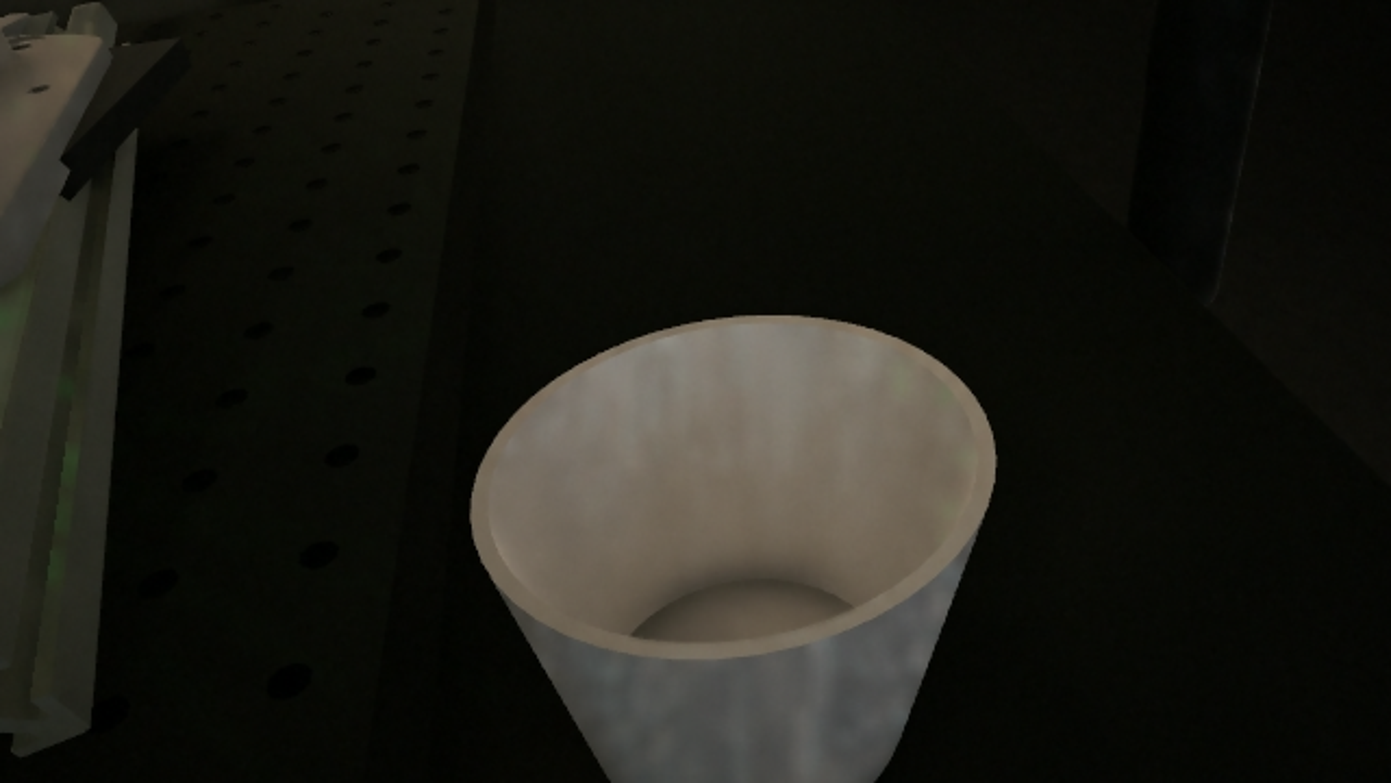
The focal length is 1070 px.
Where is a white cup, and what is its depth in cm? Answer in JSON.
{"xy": [796, 640], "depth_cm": 10.1}
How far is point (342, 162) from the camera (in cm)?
30.0
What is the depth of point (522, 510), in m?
0.13
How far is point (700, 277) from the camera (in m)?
0.25
